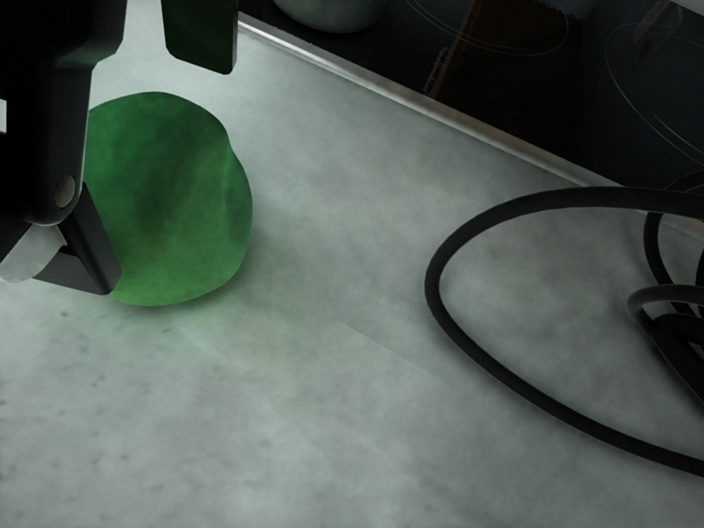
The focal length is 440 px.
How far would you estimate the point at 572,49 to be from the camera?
1.026 ft

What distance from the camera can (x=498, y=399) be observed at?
171mm

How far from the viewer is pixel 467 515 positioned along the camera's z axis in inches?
5.81

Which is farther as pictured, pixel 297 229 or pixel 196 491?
pixel 297 229

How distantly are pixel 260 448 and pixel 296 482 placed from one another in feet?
0.05

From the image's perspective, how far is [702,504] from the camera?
0.17 meters

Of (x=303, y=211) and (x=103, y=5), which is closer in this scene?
(x=103, y=5)

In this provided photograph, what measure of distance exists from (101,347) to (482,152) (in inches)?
8.04

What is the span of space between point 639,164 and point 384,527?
24.9 centimetres

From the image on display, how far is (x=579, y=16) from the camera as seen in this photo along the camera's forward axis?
1.120ft

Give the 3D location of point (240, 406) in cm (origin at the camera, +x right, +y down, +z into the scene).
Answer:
(-3.8, 4.8, 14.8)

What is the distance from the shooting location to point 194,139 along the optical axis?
11.8 cm

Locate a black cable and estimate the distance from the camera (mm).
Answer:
[675,199], 107 mm

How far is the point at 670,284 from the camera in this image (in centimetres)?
14.4

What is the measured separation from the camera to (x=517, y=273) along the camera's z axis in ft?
0.67

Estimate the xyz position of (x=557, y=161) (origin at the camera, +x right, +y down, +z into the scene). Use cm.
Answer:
(11.6, -5.8, 24.6)

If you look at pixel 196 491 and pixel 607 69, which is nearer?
pixel 196 491

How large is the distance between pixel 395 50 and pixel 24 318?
23.0 cm
